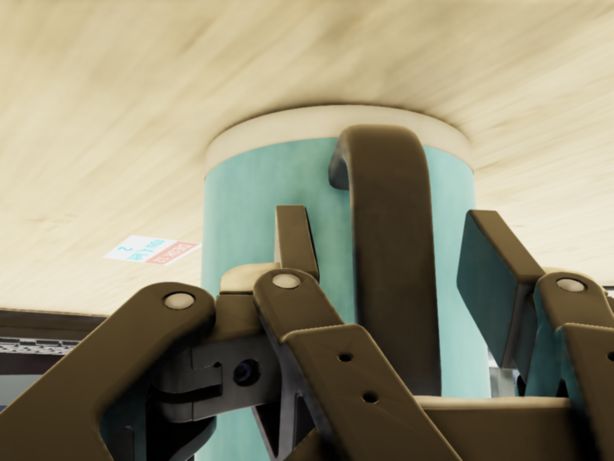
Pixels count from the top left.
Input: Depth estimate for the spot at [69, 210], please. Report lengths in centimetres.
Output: 29.5 centimetres
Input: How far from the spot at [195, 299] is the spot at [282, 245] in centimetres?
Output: 3.0 centimetres
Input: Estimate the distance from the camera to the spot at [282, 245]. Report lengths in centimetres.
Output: 14.3 centimetres
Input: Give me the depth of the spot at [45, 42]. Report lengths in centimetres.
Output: 16.8 centimetres
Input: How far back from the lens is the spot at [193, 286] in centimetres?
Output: 12.1 centimetres
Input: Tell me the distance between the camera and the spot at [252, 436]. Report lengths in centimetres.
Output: 18.1 centimetres
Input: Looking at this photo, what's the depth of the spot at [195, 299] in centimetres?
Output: 11.8 centimetres
